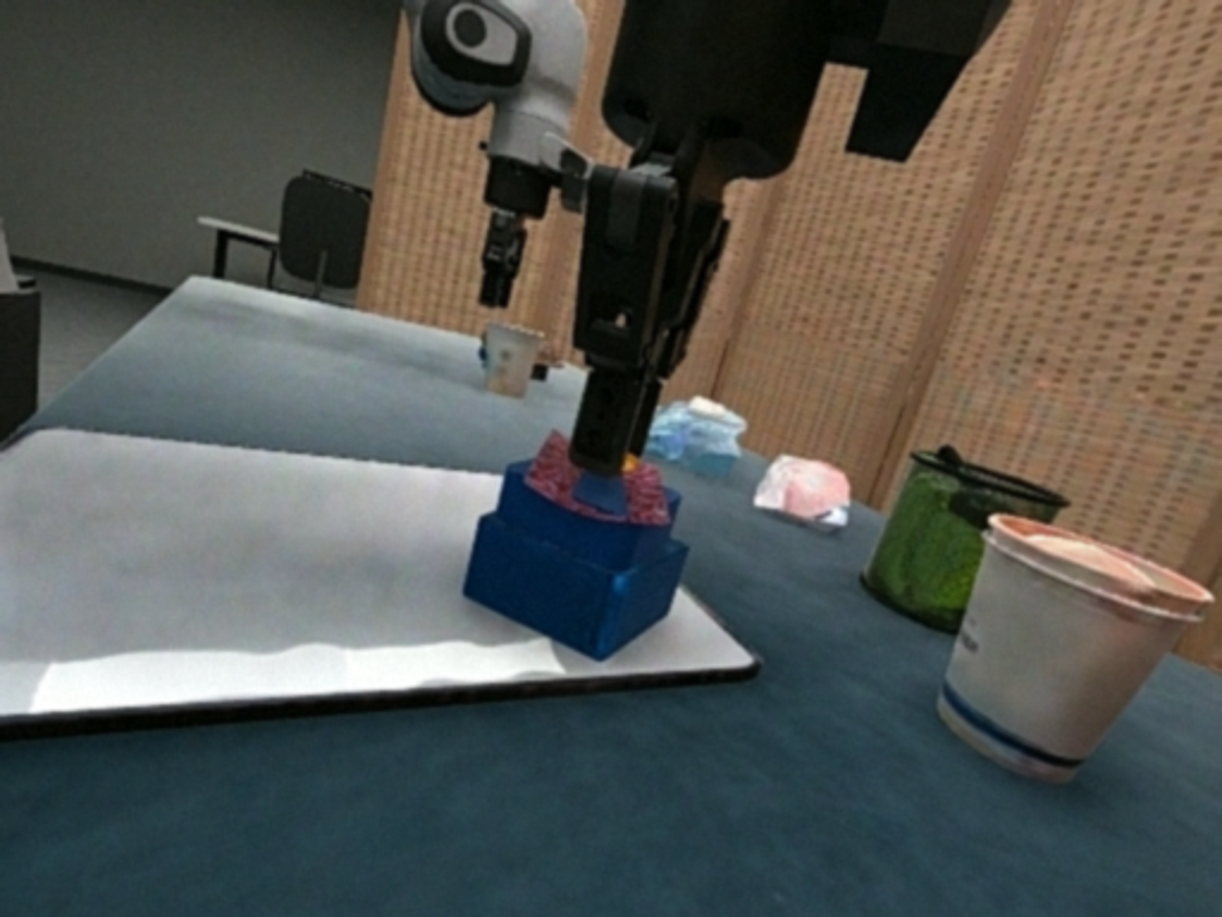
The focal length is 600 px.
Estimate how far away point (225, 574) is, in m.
0.22
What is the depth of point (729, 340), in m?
1.42
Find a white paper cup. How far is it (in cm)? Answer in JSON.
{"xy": [1091, 653], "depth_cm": 22.3}
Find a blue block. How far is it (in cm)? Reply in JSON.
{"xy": [578, 557], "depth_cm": 22.8}
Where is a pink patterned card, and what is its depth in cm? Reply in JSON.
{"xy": [557, 469], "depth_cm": 24.7}
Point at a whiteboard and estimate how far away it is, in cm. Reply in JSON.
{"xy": [373, 588], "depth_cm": 23.9}
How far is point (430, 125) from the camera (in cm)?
151.2
